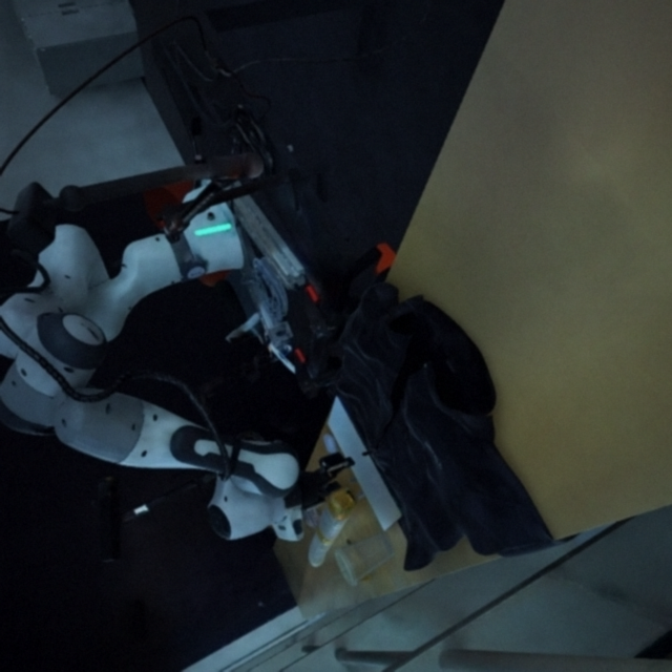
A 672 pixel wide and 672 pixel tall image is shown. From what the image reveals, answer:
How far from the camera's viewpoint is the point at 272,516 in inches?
44.68

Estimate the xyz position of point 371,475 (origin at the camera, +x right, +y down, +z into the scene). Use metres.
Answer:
(0.079, 0.314, 1.328)

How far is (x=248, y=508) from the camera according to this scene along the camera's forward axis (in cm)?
109.6

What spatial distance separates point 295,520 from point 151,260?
1.996ft

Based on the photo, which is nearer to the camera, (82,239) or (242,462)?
(242,462)

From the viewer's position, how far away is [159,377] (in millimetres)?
939

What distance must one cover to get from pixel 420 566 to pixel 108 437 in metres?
0.649

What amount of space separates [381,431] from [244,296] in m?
0.578

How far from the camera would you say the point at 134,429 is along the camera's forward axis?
0.931m

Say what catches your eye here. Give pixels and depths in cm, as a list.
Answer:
- clear plastic cup (370, 554): 141.1 cm
- black jacket (405, 426): 103.3 cm

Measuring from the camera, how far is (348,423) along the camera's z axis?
134.0 cm

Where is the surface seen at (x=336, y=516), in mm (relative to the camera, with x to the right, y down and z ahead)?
(1, 490, 1602)

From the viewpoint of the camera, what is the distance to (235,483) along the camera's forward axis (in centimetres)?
110.0

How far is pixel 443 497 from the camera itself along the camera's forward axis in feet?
3.212

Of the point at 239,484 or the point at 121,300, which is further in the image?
the point at 121,300

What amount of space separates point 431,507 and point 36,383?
0.683 meters

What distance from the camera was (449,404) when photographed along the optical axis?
911 millimetres

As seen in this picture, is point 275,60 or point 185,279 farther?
point 185,279
